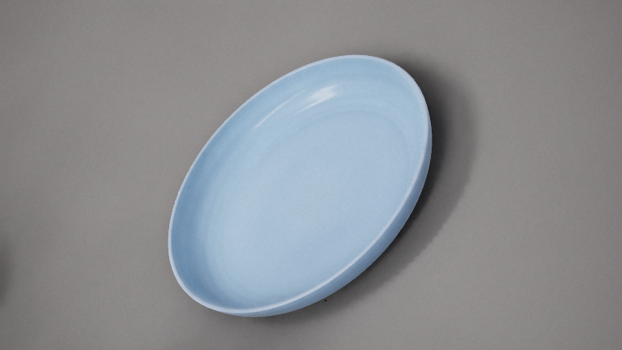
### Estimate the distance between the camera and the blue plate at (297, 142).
5 feet

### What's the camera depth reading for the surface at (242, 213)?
5 feet

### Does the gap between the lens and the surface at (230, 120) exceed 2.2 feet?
yep

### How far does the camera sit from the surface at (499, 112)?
5 feet

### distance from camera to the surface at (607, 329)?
4 feet

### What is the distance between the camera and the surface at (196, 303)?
5 feet

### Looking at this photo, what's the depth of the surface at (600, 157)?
5 feet

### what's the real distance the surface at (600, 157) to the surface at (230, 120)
1 foot

